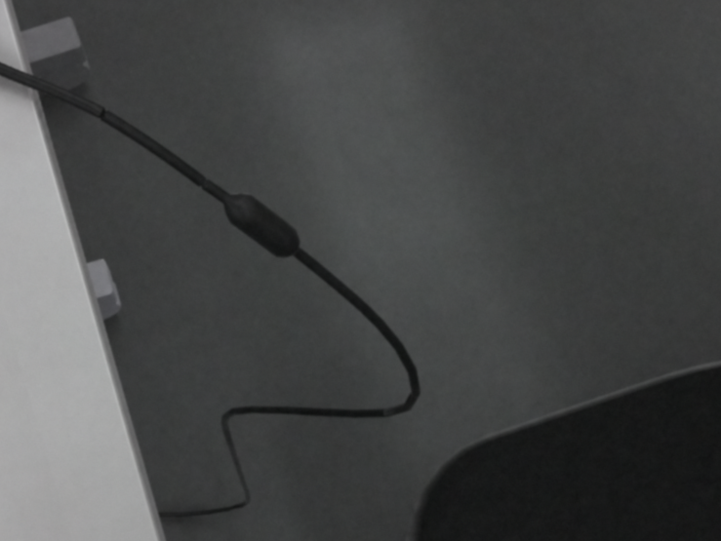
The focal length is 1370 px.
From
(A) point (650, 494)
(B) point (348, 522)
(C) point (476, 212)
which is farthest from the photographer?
(C) point (476, 212)

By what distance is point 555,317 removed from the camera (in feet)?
3.90

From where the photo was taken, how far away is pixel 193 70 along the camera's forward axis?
124.2 cm

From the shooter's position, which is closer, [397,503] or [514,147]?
[397,503]

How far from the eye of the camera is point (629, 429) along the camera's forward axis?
2.903 feet

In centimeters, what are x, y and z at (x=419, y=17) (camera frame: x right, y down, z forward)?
(5.4, -23.6, 126.7)

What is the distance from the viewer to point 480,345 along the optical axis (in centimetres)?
117.9

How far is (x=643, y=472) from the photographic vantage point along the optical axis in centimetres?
87.8

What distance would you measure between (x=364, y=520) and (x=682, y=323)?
327 mm

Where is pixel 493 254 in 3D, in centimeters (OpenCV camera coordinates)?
(11.7, -1.4, 120.3)

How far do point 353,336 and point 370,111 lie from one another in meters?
0.21

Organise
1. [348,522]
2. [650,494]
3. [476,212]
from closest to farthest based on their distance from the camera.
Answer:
[650,494], [348,522], [476,212]

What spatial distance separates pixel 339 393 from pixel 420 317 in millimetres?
97

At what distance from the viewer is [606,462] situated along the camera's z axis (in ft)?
2.88

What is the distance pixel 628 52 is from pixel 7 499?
3.235 feet

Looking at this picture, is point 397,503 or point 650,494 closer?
point 650,494

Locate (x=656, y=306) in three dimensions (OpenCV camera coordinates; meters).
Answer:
(0.259, 0.032, 1.196)

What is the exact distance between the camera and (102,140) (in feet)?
4.00

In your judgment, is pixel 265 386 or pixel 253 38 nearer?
pixel 265 386

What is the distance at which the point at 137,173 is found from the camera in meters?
1.21

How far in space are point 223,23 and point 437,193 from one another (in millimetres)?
254

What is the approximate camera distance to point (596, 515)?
870 millimetres

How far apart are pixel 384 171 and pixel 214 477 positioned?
0.31m
